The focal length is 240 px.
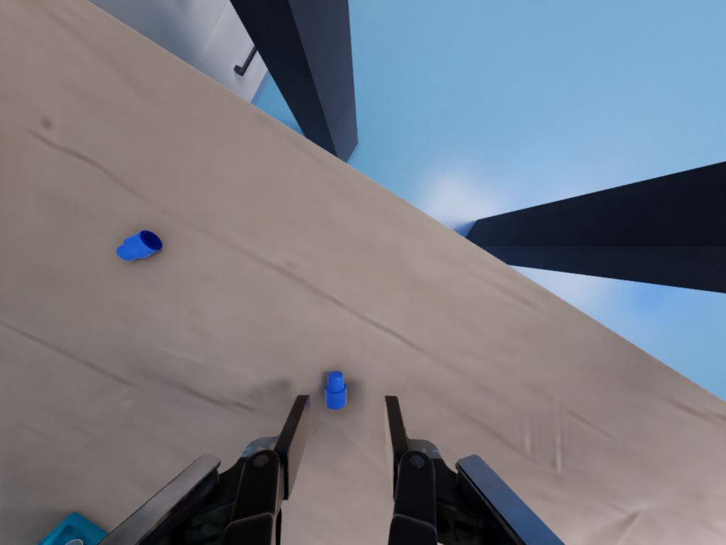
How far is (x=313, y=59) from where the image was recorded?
0.349 meters

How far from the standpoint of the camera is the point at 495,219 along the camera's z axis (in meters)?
0.717

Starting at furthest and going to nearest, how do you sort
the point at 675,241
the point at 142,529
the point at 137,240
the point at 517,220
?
the point at 517,220 > the point at 675,241 > the point at 137,240 > the point at 142,529

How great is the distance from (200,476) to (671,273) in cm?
52.2

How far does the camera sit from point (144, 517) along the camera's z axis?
6.5 cm

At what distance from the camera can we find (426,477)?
7.8 cm

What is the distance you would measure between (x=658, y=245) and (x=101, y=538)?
0.585m

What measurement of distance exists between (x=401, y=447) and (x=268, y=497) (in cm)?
4.9

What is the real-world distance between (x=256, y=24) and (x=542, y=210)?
61.4cm

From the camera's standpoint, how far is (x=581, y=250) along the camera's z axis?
393 mm

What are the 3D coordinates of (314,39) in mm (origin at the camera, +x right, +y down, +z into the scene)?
(-66, -318, 327)

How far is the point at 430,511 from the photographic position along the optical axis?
68 mm

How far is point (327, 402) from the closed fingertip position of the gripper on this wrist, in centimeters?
2.1

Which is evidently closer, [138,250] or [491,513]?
[491,513]

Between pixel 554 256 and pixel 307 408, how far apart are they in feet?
1.817

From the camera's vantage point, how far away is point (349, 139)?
0.724 meters

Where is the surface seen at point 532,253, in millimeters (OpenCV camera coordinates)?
(377, -42, 530)

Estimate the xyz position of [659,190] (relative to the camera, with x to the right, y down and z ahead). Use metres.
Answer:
(0.393, -0.109, 0.317)

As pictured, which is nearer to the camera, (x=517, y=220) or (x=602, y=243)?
(x=602, y=243)

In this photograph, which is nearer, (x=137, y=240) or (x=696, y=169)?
(x=137, y=240)

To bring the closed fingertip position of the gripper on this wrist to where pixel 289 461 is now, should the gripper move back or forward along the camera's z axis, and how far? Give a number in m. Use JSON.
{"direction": "back", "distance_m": 0.038}

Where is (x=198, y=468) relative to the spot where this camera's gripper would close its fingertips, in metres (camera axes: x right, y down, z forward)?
(-0.047, -0.010, -0.051)

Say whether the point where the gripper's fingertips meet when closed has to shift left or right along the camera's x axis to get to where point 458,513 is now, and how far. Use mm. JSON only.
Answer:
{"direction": "right", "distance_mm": 38}

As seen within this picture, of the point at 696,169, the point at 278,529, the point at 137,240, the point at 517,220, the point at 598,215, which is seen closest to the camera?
the point at 278,529

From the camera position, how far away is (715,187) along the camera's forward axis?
0.860 feet

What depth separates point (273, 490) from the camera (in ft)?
0.242

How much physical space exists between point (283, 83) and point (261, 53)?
61mm
